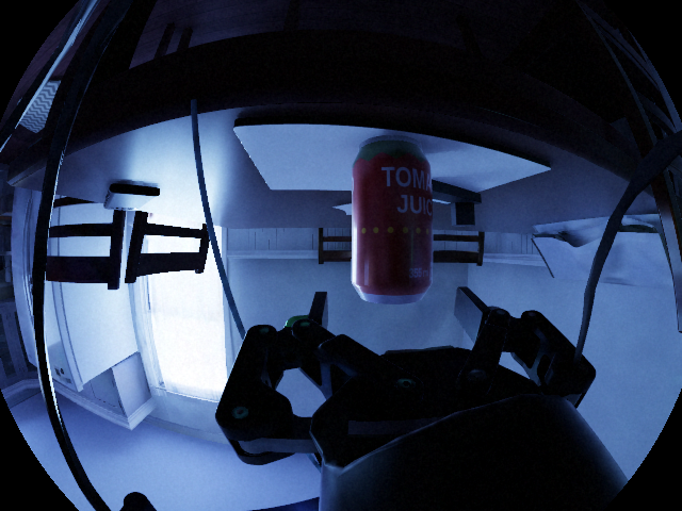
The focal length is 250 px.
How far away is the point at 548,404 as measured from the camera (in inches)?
1.19

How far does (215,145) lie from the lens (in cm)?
19.1

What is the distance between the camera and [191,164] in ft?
0.751

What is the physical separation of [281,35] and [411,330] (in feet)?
6.141

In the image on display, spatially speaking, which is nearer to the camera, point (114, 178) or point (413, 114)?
point (413, 114)

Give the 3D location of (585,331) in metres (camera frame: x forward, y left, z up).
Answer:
(0.059, -0.091, -0.028)

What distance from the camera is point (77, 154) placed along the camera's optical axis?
5.17 inches

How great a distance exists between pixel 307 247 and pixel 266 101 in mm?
1585

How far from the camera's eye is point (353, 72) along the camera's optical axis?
129 mm

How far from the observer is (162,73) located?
0.498 ft

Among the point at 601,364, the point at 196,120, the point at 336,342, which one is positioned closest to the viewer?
the point at 336,342

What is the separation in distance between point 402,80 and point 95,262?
792mm

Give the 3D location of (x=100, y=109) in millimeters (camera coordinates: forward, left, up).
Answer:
(117, 204, 124)

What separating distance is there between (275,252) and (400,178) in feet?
5.247

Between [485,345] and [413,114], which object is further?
[413,114]

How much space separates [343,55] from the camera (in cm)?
16.2

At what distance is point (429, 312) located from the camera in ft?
5.823
